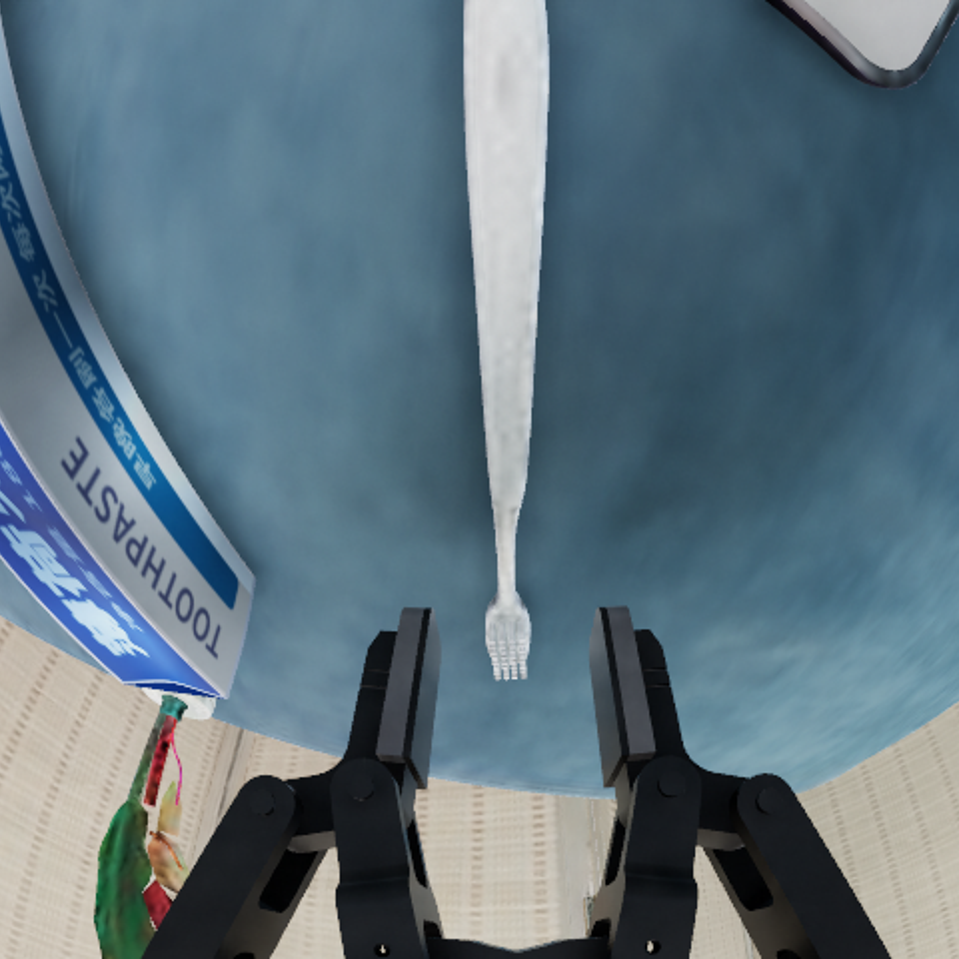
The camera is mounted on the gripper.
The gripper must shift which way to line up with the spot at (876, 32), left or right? right
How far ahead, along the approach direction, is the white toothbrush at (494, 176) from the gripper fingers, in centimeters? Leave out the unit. 3.0
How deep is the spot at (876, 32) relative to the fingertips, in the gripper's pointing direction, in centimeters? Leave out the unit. 3.2
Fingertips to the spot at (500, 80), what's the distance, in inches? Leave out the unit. 4.5
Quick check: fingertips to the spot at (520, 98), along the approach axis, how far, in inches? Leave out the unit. 1.2
